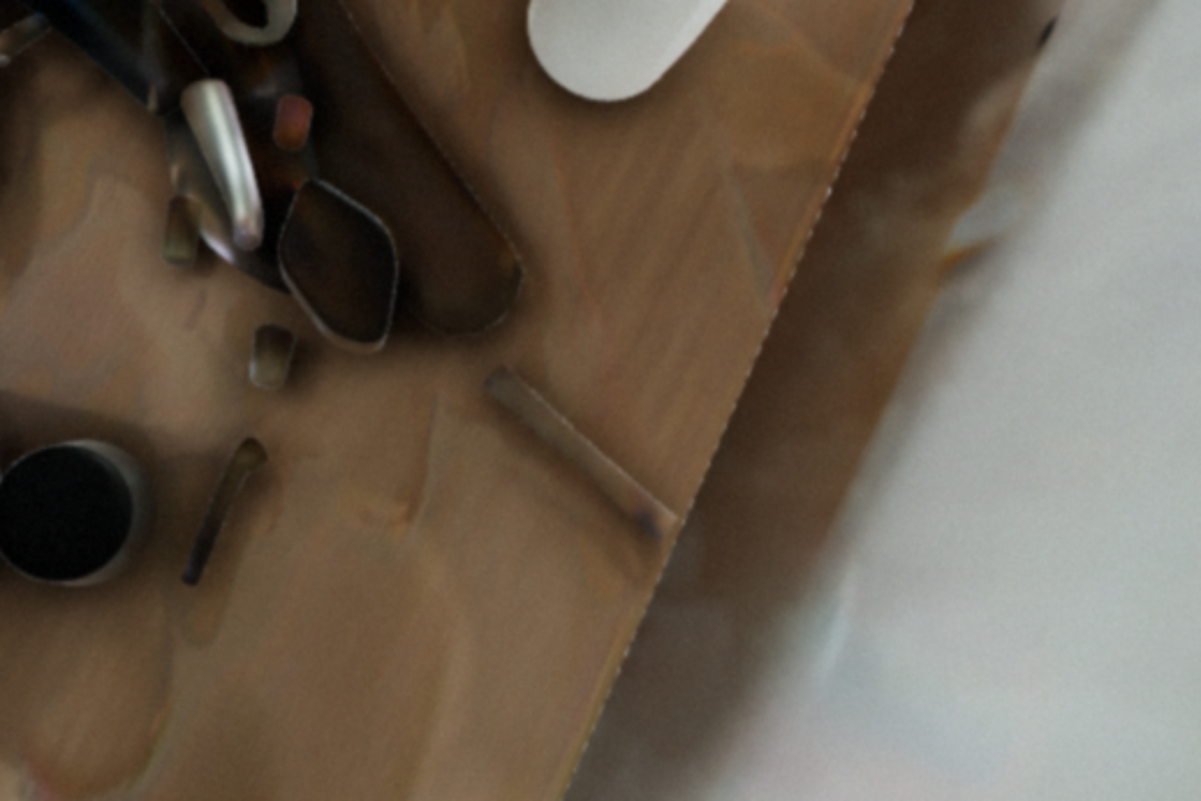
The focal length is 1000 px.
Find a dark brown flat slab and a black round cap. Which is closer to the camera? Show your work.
Dark brown flat slab: at (373, 147), depth ~ 21.3 cm
Black round cap: at (100, 503), depth ~ 18.9 cm
Depths: 18.9 < 21.3
Answer: black round cap
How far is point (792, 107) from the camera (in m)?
0.24
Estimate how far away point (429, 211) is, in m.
0.21
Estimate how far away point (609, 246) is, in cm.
23.1
